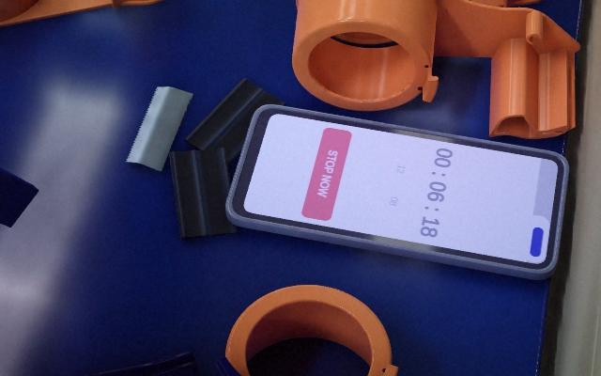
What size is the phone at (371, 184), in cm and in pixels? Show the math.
Actual span ≈ 17.3 cm
Edges: (238, 161), (563, 219)
Span in pixels = √((563 − 238)² + (219 − 161)²) = 330 px
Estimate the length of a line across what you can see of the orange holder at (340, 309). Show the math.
Actual span ≈ 7.0 cm
Edges: (231, 330), (384, 330)
Span in pixels = 384 − 231 = 153 px
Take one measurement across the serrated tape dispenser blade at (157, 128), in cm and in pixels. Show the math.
Actual span ≈ 2.0 cm
Edges: (142, 122), (175, 136)
Span in pixels = √((175 − 142)² + (136 − 122)²) = 36 px
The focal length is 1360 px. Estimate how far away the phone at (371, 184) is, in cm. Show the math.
Depth = focal length × actual span ÷ span in pixels = 1360 × 17.3 ÷ 330 = 71.3 cm
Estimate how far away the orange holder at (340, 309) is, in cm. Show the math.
Depth = focal length × actual span ÷ span in pixels = 1360 × 7.0 ÷ 153 = 62.2 cm
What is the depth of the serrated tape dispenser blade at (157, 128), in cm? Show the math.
Depth = focal length × actual span ÷ span in pixels = 1360 × 2.0 ÷ 36 = 75.6 cm
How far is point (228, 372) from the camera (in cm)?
58.8
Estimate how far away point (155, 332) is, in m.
0.67
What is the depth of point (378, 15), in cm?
69.9
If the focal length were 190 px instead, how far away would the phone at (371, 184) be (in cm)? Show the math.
Depth = focal length × actual span ÷ span in pixels = 190 × 17.3 ÷ 330 = 10.0 cm
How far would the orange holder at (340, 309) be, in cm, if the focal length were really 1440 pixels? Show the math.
Depth = focal length × actual span ÷ span in pixels = 1440 × 7.0 ÷ 153 = 65.9 cm
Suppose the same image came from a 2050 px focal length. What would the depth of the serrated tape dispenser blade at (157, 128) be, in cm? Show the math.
Depth = focal length × actual span ÷ span in pixels = 2050 × 2.0 ÷ 36 = 113.9 cm
